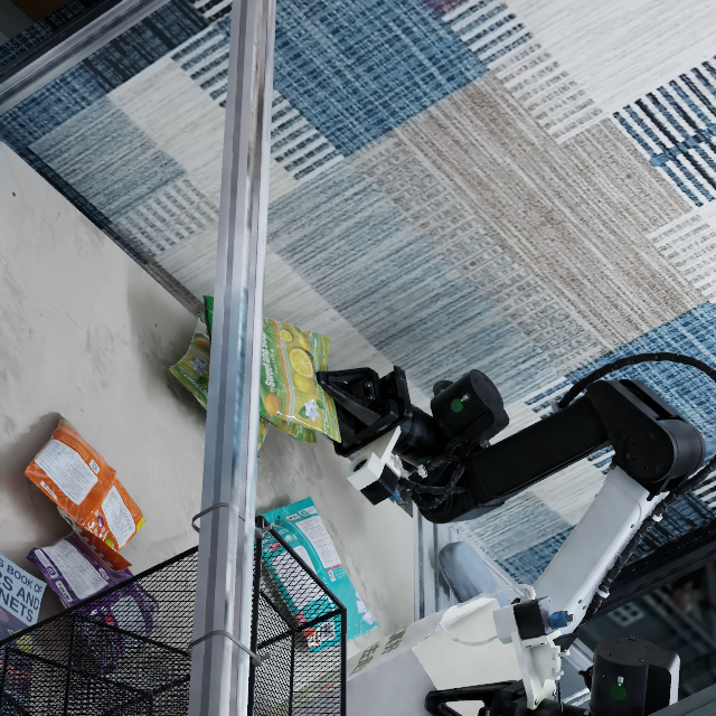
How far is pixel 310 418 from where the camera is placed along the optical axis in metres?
2.79

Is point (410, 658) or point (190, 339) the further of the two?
point (190, 339)

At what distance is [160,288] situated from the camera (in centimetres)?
287.4

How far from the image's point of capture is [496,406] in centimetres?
291.7

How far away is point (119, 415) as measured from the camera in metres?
2.68

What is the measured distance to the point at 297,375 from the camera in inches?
110.53

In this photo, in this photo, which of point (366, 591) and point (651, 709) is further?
point (366, 591)

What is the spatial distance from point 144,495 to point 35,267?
25.3 cm

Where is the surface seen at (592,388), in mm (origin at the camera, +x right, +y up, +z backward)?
(245, -32, -2814)

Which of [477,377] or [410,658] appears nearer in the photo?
[410,658]

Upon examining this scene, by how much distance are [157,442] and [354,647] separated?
328 mm

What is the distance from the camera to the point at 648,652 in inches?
89.43

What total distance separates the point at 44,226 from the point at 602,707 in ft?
2.70

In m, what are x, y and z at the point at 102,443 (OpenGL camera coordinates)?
(-0.250, -0.084, -2.631)

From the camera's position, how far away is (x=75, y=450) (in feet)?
8.29

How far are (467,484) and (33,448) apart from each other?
56.8cm

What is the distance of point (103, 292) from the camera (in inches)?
109.07
